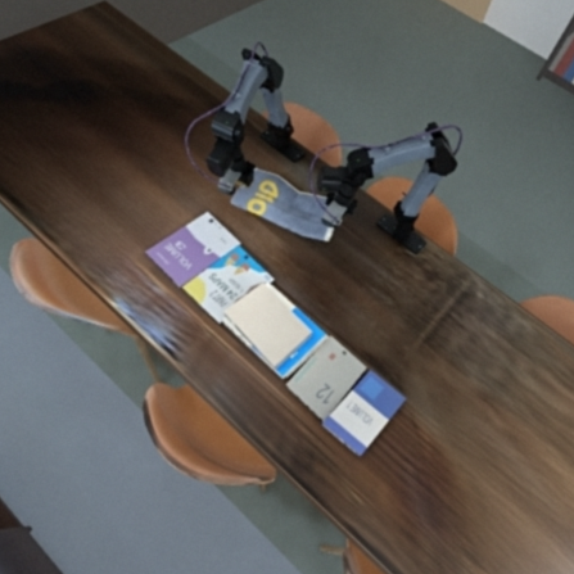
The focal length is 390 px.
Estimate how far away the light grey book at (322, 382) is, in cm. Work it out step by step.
Physical size ≈ 21.5 cm
Endpoints: (304, 403), (350, 352)
Size in pixels = √((350 − 304)² + (403 − 352)²) = 69 px
Distance = focal length × physical size ÷ size in pixels = 390 × 21.5 ÷ 69 = 121.5 cm
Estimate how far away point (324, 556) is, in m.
1.637
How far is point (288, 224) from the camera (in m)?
1.338
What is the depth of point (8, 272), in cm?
199.1
